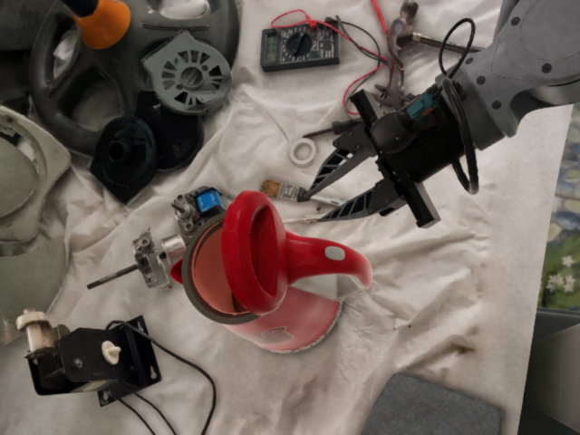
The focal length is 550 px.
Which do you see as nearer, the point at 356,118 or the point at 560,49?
the point at 560,49

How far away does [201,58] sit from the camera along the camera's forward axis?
934mm

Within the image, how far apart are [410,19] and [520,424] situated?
82.2 centimetres

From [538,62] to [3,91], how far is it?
0.926 m

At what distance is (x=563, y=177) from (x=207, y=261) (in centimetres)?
105.7

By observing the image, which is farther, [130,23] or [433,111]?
[130,23]

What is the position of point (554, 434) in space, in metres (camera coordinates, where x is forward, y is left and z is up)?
(1.100, -0.524, -0.431)

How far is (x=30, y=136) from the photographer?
3.056ft

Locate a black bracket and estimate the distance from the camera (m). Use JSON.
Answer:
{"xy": [49, 360], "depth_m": 0.747}

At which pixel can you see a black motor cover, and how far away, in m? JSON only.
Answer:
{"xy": [176, 129], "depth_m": 0.911}

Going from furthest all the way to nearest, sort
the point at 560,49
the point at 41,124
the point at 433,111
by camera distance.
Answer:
the point at 41,124 → the point at 433,111 → the point at 560,49

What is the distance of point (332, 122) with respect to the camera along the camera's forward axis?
845 millimetres

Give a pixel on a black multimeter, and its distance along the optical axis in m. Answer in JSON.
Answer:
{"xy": [294, 39], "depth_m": 0.893}

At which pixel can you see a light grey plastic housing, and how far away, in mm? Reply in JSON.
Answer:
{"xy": [60, 161], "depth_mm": 961}

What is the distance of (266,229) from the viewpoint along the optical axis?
0.536 meters

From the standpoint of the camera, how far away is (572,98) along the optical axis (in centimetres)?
45.7

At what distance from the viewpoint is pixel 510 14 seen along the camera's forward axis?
0.426 meters

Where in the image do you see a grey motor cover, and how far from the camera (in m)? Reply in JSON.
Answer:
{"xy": [159, 59], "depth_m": 0.926}

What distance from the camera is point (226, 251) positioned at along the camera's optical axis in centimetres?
48.9

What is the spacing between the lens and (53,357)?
74.9cm

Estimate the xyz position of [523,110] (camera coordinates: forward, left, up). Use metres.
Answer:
(0.491, -0.206, 0.095)

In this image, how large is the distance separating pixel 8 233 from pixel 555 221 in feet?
3.903
